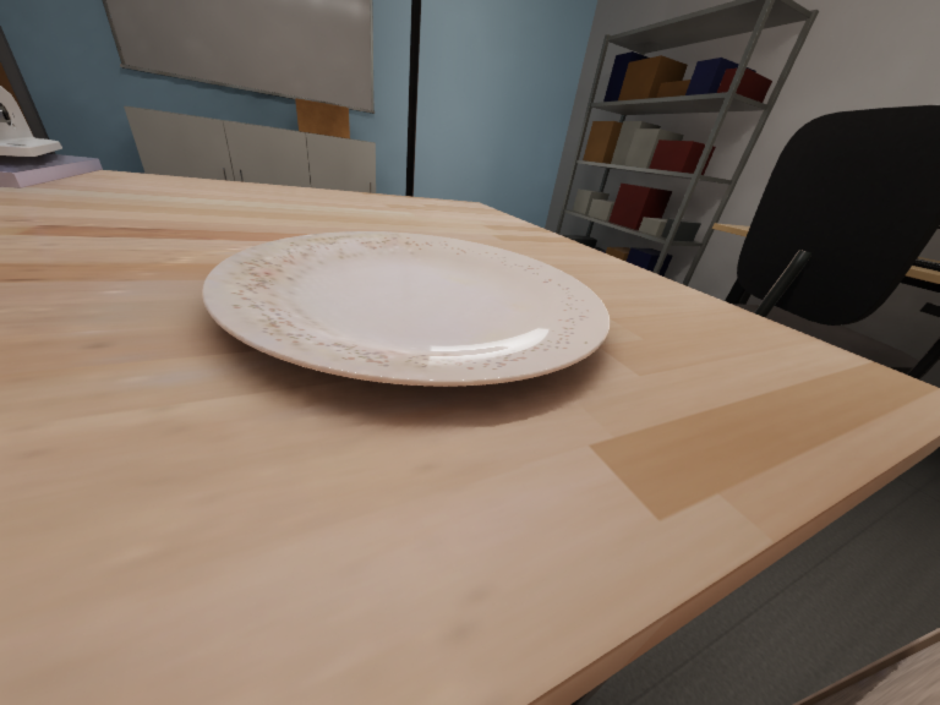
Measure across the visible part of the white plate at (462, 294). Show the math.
Physical size ≈ 22.4 cm
Opposite edges: (201, 293), (609, 324)
Size in the image = √((609 - 201)² + (324 - 293)²) = 409 px
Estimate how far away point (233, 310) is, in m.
0.161
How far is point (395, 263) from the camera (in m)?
0.298
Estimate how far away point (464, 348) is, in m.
0.182
